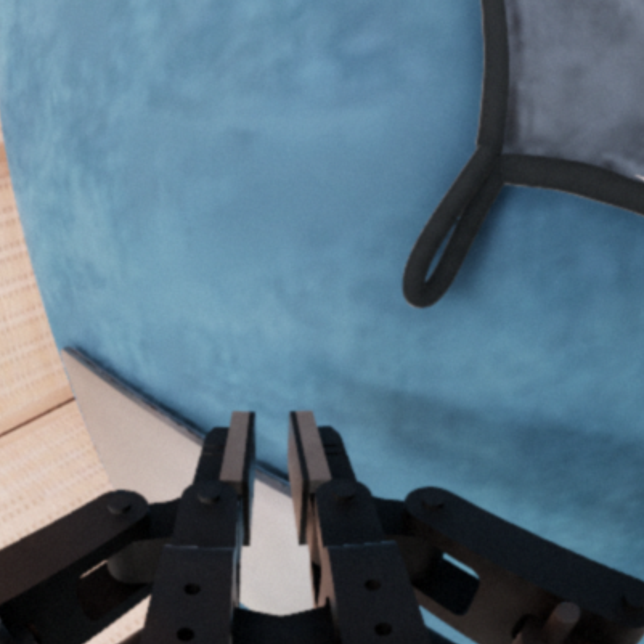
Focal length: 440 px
### For this image, determine the depth of the spot at (561, 158).
1. 14.7 cm
2. 9.1 cm
2.

### What is the true 3D distance from the spot at (562, 354) to the spot at (293, 60)?
1. 3.1 cm
2. 12.1 cm
3. 23.9 cm
4. 6.1 cm
2.

### What depth would a depth sensor at the camera report for the spot at (471, 196)?
1. 1.2 cm
2. 5.0 cm
3. 2.5 cm
4. 10.2 cm
4.

### Length of the straight line joining the spot at (619, 519) and the spot at (471, 196)?
1. 8.2 cm
2. 31.0 cm
3. 19.9 cm
4. 12.8 cm
4.

### the depth at the spot at (619, 519)?
1. 12.7 cm
2. 19.2 cm
1.

### Quick one: the spot at (138, 187) or the spot at (506, 84), which is farther out from the camera?
1. the spot at (506, 84)
2. the spot at (138, 187)
2.

### Find the real distance, not the image one, between the spot at (506, 84) and the spot at (561, 158). Measure in cm.
2.2 cm.

